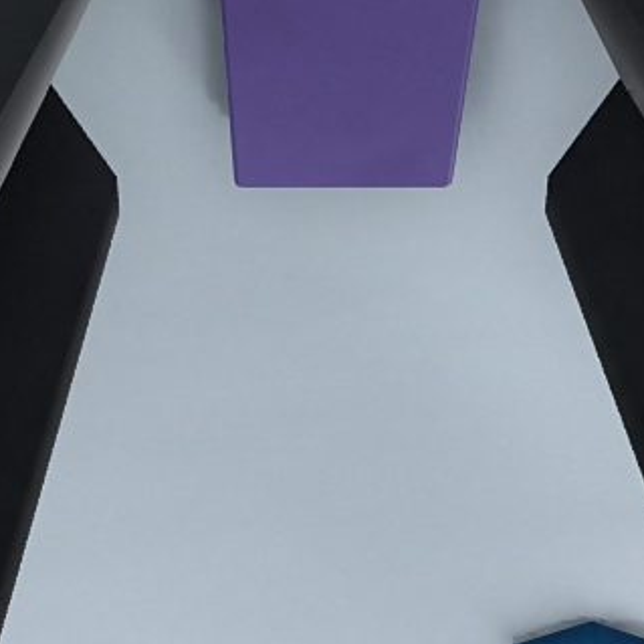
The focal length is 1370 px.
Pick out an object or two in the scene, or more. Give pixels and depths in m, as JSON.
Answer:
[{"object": "purple domino", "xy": [344, 49], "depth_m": 0.113}]

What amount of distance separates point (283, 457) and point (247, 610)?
67 millimetres

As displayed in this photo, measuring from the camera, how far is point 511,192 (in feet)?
0.466

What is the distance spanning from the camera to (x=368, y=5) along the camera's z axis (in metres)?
0.108

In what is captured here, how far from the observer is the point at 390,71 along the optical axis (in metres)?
0.115

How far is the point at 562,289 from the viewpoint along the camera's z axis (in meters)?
0.158

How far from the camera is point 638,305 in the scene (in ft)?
0.265

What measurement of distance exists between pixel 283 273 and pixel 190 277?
0.011 metres

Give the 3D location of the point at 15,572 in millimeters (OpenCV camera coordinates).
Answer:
(-15, 12, 66)

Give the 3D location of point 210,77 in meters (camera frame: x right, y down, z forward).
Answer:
(-0.010, -0.023, 0.126)

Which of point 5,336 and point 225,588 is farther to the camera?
point 225,588

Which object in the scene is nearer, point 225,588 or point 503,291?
point 503,291

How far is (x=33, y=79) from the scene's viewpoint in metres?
0.071

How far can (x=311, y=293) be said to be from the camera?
15.9cm

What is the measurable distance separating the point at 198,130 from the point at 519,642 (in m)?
0.165

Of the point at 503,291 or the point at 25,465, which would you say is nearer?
the point at 25,465

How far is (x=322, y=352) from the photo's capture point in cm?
17.0

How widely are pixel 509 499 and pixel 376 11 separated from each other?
11.5cm
